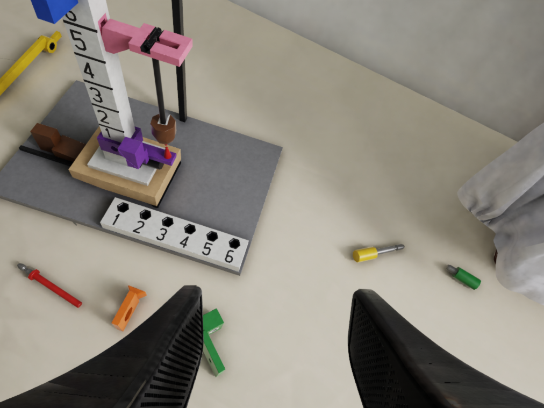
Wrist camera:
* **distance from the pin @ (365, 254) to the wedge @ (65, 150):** 37.3 cm
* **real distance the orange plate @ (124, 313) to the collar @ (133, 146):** 16.1 cm
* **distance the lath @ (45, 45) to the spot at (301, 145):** 38.6 cm
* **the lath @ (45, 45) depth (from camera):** 52.5 cm
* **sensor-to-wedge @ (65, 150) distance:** 43.7 cm
